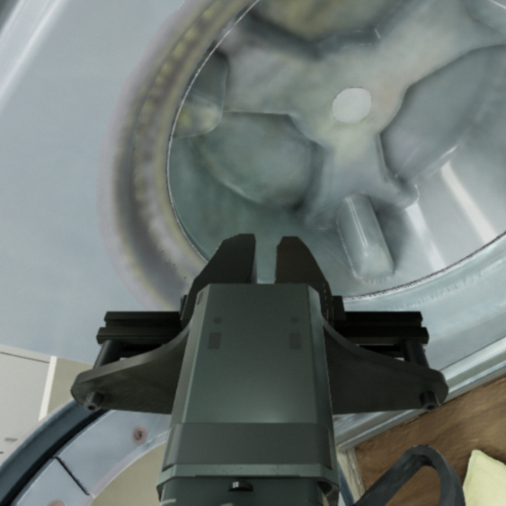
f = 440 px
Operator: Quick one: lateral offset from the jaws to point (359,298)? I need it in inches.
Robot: Right 2.5 in
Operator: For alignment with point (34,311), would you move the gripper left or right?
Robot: Left
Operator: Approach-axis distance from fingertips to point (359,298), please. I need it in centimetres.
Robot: Roughly 9.4 cm
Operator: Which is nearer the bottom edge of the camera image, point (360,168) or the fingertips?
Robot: The fingertips
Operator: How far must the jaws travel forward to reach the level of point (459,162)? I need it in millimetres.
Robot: Roughly 169 mm
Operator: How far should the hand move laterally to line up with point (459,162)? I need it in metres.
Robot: Right 0.145 m
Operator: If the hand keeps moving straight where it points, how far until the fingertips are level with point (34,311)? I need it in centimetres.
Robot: Roughly 1.4 cm
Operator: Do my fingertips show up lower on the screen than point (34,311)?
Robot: No
